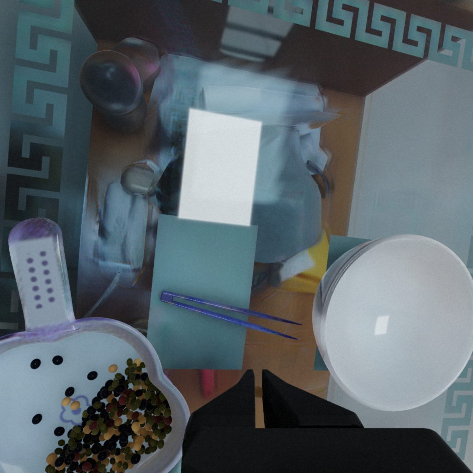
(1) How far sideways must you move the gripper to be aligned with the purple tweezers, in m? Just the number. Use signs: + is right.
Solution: -0.061
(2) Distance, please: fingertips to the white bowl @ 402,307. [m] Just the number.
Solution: 0.155
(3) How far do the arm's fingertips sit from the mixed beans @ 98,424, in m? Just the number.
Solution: 0.129
